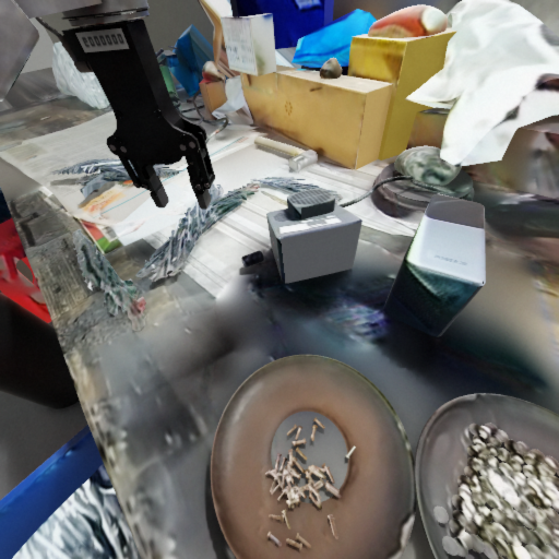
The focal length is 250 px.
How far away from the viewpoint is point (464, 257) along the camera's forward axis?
172mm

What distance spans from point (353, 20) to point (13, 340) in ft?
2.394

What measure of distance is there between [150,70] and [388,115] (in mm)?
312

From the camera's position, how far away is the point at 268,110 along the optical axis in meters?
0.501

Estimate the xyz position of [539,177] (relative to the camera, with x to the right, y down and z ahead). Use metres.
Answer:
(0.307, -0.120, 0.297)

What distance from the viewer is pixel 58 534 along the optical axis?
9.26 inches

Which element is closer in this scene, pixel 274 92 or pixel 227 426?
pixel 227 426

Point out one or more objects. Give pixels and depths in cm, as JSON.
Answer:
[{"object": "grey dish", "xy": [452, 428], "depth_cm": 15.5}, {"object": "white plastic bag", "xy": [507, 83], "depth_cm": 26.6}, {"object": "tan box", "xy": [306, 117], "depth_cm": 42.3}, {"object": "small upright box", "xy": [421, 304], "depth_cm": 18.8}]

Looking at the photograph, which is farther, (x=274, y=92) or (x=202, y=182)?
(x=274, y=92)

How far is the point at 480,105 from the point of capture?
27.5cm

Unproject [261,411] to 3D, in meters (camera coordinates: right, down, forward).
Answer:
(-0.012, 0.091, 0.174)

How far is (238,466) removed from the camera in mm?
154

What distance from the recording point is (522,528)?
0.126 meters

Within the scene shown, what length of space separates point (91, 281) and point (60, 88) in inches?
41.60

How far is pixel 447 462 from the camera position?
0.481 ft

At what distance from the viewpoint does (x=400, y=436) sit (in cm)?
15.1

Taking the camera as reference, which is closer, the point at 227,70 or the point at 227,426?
the point at 227,426

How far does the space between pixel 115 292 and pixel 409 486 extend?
0.945 ft
